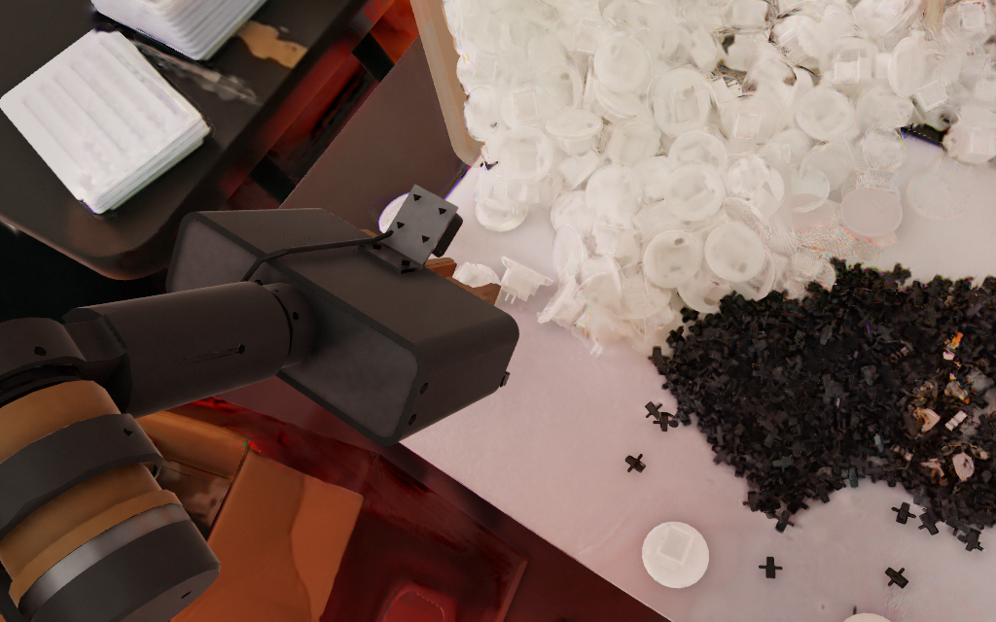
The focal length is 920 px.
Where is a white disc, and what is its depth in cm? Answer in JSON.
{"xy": [866, 209], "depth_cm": 51.5}
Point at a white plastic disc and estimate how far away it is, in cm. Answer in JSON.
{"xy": [681, 561], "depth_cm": 44.4}
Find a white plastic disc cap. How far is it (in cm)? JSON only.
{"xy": [564, 309], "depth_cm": 51.3}
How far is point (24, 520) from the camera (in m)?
0.253
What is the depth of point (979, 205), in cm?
52.0
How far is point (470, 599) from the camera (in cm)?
110.2
